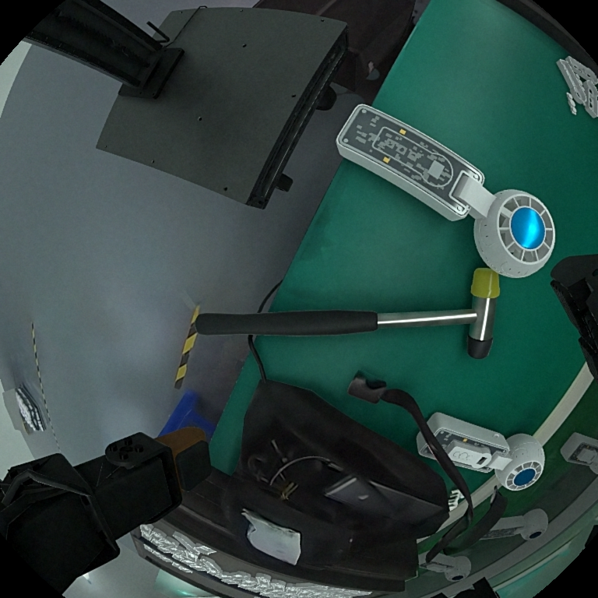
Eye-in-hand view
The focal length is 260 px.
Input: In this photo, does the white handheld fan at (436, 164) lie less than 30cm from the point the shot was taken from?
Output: Yep
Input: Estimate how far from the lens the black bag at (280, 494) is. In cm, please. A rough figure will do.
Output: ~19cm
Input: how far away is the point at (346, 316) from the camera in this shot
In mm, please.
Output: ~189mm
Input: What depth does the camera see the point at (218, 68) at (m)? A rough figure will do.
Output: ~0.44m
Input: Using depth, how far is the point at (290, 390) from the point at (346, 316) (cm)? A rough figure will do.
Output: ~9cm
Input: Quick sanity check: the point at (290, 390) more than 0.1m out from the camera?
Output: Yep
